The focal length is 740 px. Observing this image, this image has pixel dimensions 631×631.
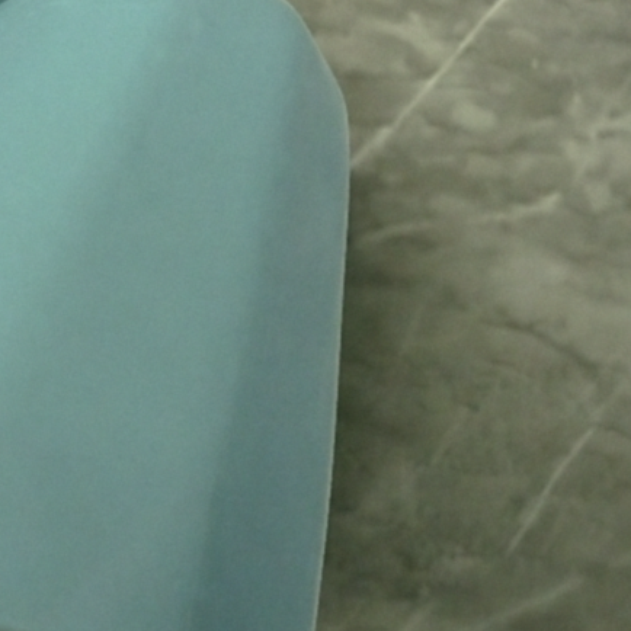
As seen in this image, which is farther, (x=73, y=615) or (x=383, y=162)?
(x=383, y=162)

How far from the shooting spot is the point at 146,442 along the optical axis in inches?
2.53

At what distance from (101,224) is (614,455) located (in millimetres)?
128

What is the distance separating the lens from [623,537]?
0.159m

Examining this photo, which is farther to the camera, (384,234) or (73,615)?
(384,234)

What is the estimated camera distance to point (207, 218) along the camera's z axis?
8.0 cm

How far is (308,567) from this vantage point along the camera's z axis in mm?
79

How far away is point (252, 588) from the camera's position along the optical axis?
0.227 ft

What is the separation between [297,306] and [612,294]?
0.331 ft

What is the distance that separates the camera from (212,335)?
0.074m

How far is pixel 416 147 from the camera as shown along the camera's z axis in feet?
0.548

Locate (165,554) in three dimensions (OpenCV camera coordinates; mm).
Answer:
(-12, 19, 61)

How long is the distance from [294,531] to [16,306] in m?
0.036

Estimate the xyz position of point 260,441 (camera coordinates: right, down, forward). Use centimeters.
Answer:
(-0.5, 1.2, 7.5)

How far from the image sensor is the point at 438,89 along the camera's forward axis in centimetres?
16.8

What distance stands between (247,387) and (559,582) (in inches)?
4.40
